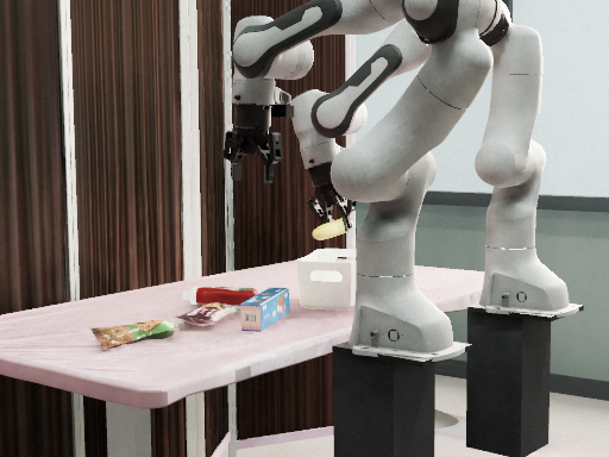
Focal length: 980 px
Q: Depth reading at the blue cookie box at pixel (271, 302)?
A: 2.09m.
Q: Depth reading at the surface at (105, 425)?
A: 2.58m.
Q: Depth reading at the surface at (431, 445)?
A: 1.90m.
Q: Depth reading at the white bin at pixel (327, 279)?
A: 2.46m.
Q: Depth reading at the surface at (49, 321)?
A: 2.14m.
Q: Depth reading at the surface at (44, 76)?
A: 2.32m.
